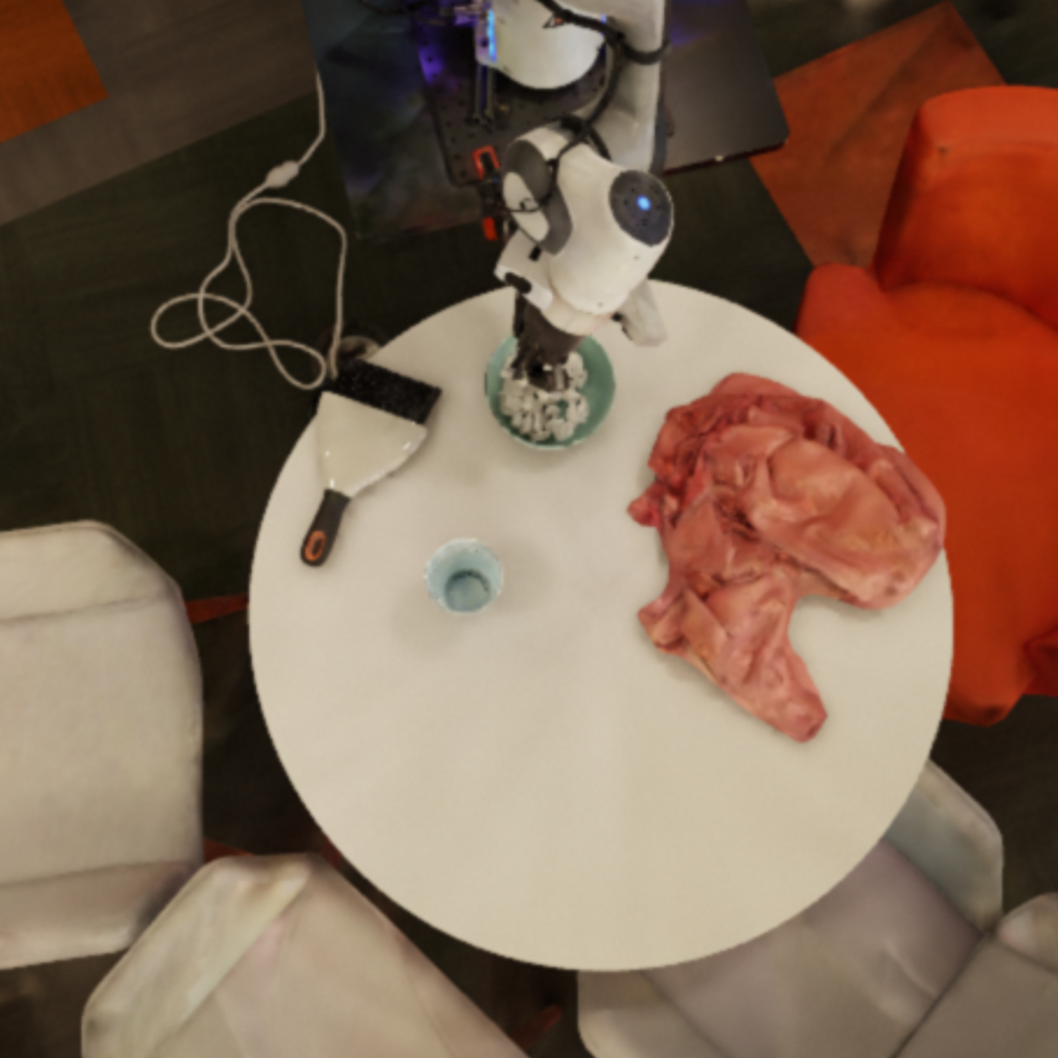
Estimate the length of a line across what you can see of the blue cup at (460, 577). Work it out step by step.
Physical span ≈ 9.5 cm
Edge pixels: (424, 577), (503, 577)
Span in the image = 503 - 424 = 79 px
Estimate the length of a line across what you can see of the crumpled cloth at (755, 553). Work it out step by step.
Physical span ≈ 39.1 cm
Edge pixels: (683, 659), (847, 418)
Span in the image = √((847 - 683)² + (659 - 418)²) = 292 px
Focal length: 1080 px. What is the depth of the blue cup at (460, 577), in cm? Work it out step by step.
Distance from the camera = focal length × physical span / span in the image = 1080 × 9.5 / 79 = 129.9 cm
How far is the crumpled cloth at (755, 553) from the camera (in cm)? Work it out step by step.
Distance from the camera = focal length × physical span / span in the image = 1080 × 39.1 / 292 = 144.6 cm
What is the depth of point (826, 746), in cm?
136.2
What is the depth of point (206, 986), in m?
1.529
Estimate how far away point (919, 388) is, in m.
1.807
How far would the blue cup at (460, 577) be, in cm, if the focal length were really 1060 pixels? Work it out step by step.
Distance from the camera = focal length × physical span / span in the image = 1060 × 9.5 / 79 = 127.5 cm
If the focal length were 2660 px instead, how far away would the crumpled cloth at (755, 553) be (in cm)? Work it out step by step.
Distance from the camera = focal length × physical span / span in the image = 2660 × 39.1 / 292 = 356.2 cm
